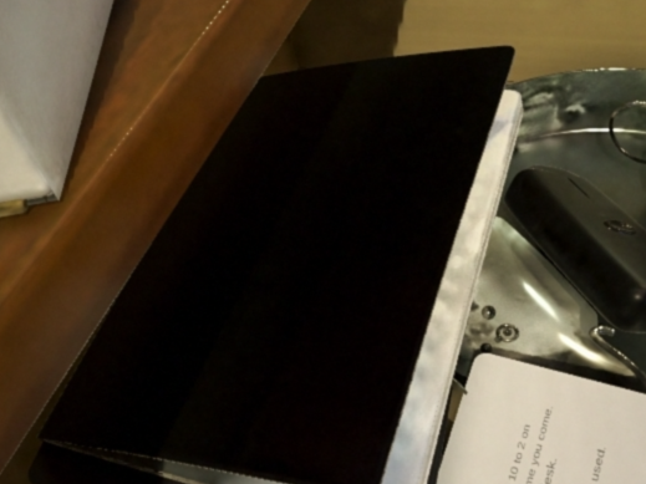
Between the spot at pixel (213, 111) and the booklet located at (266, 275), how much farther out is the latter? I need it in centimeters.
5.6 centimetres.
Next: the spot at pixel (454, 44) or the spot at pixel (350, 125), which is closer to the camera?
The spot at pixel (350, 125).
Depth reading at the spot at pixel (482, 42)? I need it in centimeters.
26.7 centimetres.
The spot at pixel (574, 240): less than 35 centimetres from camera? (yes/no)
Yes.
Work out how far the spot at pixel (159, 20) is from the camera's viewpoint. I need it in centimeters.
11.7 centimetres.
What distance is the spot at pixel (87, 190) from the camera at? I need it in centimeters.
9.3 centimetres.
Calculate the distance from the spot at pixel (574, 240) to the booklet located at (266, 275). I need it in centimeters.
7.6 centimetres.
